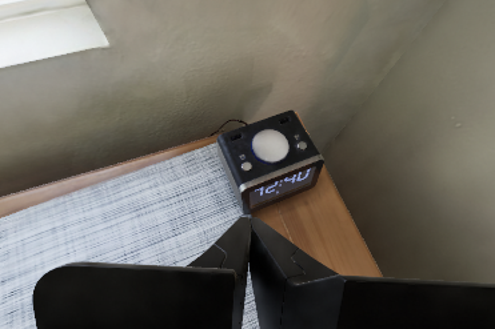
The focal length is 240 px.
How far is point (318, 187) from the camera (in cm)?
30.4
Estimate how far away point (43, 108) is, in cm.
30.0
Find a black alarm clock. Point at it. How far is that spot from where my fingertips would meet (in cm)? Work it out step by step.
Where the fingertips would meet: pixel (247, 229), depth ≈ 10.7 cm
Black alarm clock: pixel (267, 172), depth ≈ 24.3 cm
Ahead = object depth - fingertip depth = 24.3 - 10.7 = 13.6 cm
Right of the fingertips ≈ 3.0 cm
Down from the fingertips ≈ -1.9 cm
Distance = √(ahead² + right² + down²) = √(13.6² + 3.0² + (-1.9)²) = 14.1 cm
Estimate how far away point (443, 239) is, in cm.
46.4
